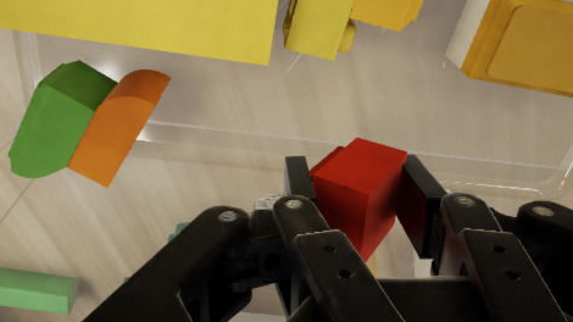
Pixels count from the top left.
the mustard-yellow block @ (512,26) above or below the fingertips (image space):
Above.
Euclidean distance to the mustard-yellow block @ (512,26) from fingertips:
78mm.
